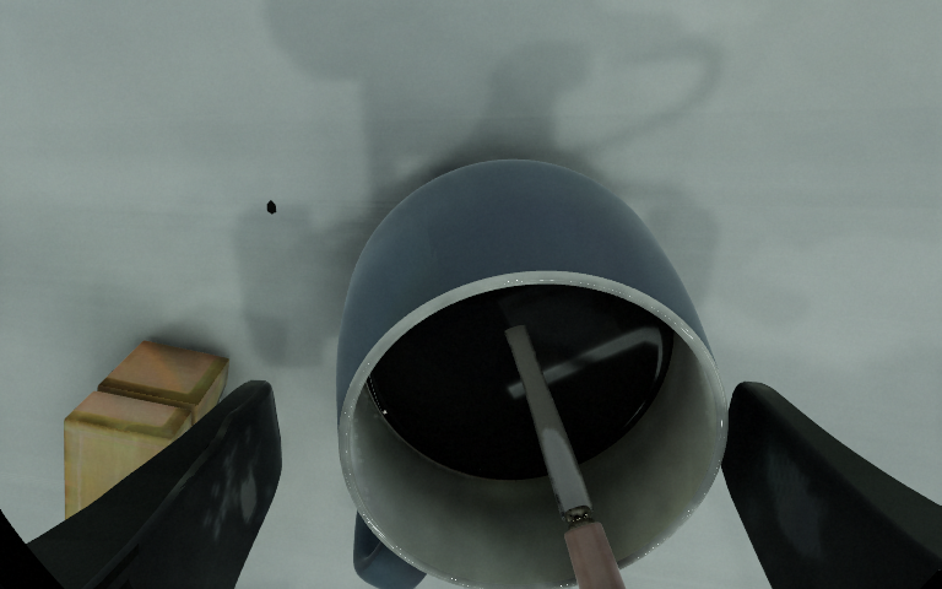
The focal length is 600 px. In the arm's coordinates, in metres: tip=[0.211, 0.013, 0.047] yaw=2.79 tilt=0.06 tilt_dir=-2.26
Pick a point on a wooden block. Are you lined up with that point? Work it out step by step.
Wooden block: at (168, 377)
Where the gripper would land: (491, 353)
Error right in the image ≈ -0.101 m
Error up in the image ≈ -0.023 m
Image right, in the arm's axes = (cos(yaw), sin(yaw)) = (cos(2.79), sin(2.79)) = (-0.939, 0.344)
Image up, in the arm's axes = (-sin(yaw), cos(yaw)) = (-0.344, -0.939)
Move = error right * image right + error up * image up = -0.101 * (-0.939, 0.344) + (-0.023) * (-0.344, -0.939) = (0.103, -0.013) m
New position = tip + move = (0.211, 0.013) + (0.103, -0.013) = (0.314, 0.000) m
Distance to move = sqrt(0.103^2 + (-0.013)^2) = 0.104 m
Lined up (within 0.02 m)? 0.104 >= 0.02, so no
